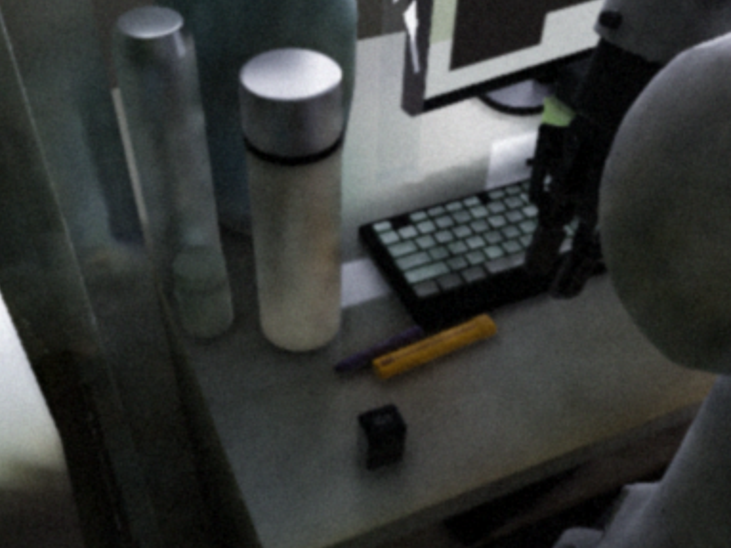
Estimate how far from the lens the small black block at (x=378, y=449) is. Give it in cm. Digits only.
54.1
how far away is the purple pen at (x=411, y=333) from the camera in this shot
Give it in cm. Digits only.
64.1
Looking at this photo, what's the depth of the grey-green bottle at (x=205, y=295)? Give it in cm. Digits only.
61.1
Identify whichever of the cream flask at (x=296, y=249) and the point at (x=430, y=302) lies farther from the camera.
point at (x=430, y=302)
What's the straight distance from the cream flask at (x=296, y=249) over to the point at (x=697, y=526)? Give it in cm. Digits only.
31.2
Estimate how far the grey-green bottle at (x=205, y=295) lies from the small black block at (x=378, y=449) in the physical scene. Give it in cm. Digits only.
17.9
